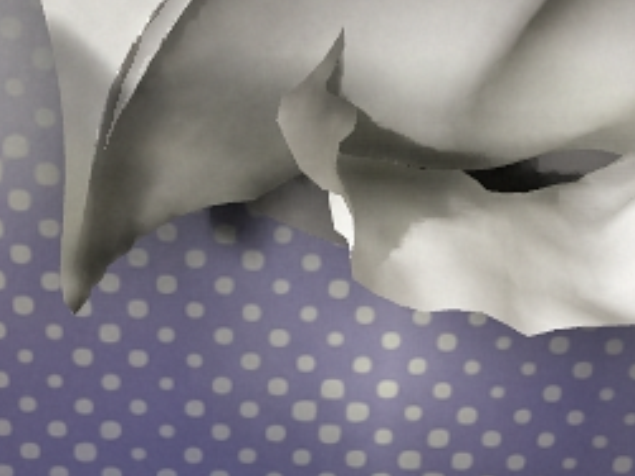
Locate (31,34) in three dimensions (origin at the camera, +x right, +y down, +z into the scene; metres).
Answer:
(-0.023, -0.016, 0.118)

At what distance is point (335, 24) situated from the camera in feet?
0.303

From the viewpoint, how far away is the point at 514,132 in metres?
0.112

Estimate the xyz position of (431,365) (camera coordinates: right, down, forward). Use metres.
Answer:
(0.010, 0.012, 0.131)

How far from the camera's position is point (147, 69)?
0.300 ft

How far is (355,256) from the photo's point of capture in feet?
0.339

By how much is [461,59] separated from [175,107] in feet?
0.063

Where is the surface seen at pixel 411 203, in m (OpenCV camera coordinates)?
(0.007, -0.003, 0.110)

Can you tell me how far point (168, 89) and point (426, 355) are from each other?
0.046m

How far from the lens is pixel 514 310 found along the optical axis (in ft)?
0.343

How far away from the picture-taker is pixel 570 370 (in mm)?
132

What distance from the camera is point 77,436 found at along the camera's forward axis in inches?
5.26

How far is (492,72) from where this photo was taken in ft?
0.321

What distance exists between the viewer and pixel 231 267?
12.7 cm
